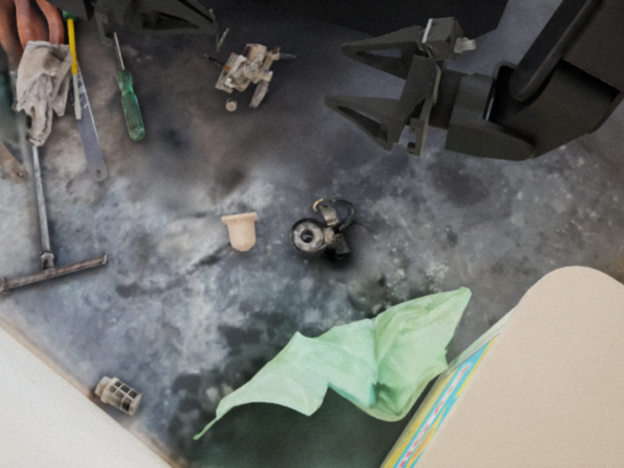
Prompt: Which of the beige mesh filter at <110, 392> and the crumpled rag at <31, 75> is at the greater distance from the camera? Use a full sentence.
Response: Seen from the camera, of the beige mesh filter at <110, 392> and the crumpled rag at <31, 75> the further one is the crumpled rag.

Prompt: Camera distance of the point at <283, 392>? Use a full sentence.
Response: The point at <283, 392> has a depth from the camera of 0.716 meters.

Prompt: how far away is the green plastic bag at <379, 355> from the camera in this shot
Use a full sentence.
Response: The range from the camera to the green plastic bag at <379, 355> is 0.795 meters.

Prompt: At what distance from the camera does the point at <567, 26> appear? Tell me briefly.
Response: The point at <567, 26> is at a depth of 0.568 meters.

